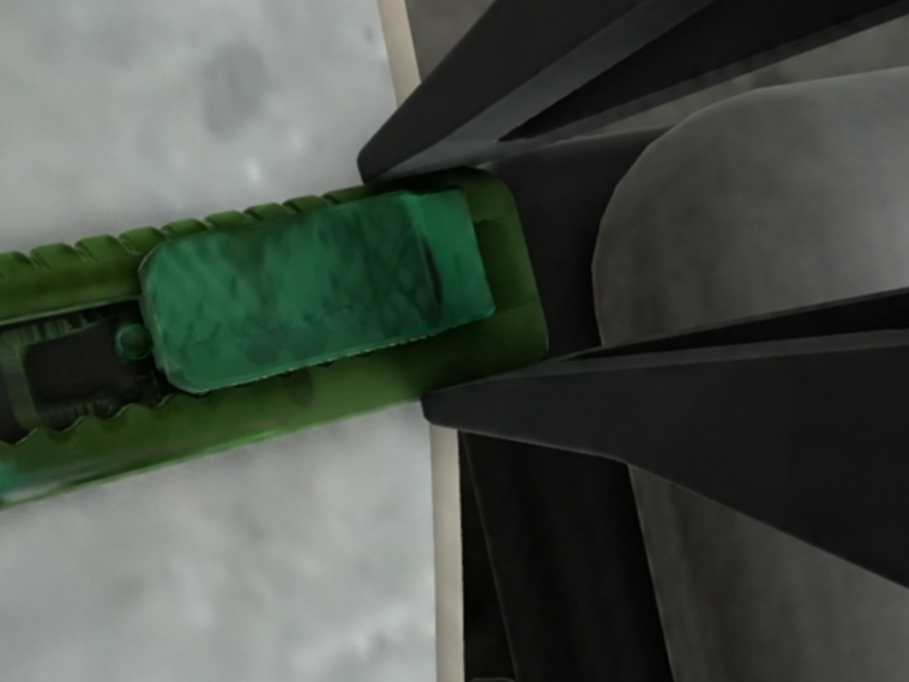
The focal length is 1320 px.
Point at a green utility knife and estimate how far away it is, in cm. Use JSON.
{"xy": [357, 319], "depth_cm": 13.2}
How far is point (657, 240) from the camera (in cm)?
27.4
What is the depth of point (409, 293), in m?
0.13
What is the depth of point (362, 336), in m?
0.13
